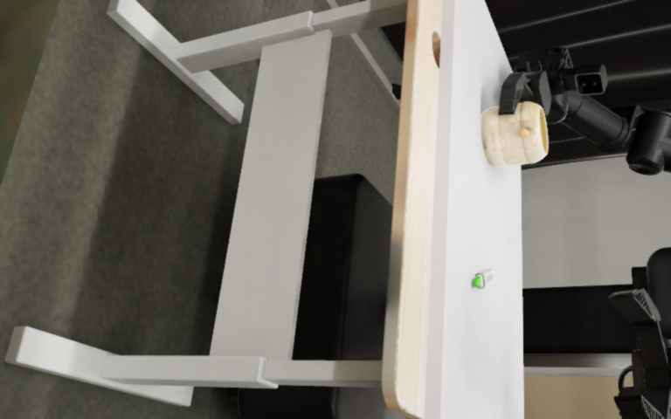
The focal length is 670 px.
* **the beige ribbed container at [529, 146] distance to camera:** 44 in.
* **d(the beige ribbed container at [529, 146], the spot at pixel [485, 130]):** 3 in.
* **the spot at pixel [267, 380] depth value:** 40 in.
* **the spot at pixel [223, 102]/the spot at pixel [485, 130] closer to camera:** The spot at pixel [485, 130].
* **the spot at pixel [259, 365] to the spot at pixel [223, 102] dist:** 29 in.
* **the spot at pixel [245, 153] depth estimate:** 49 in.
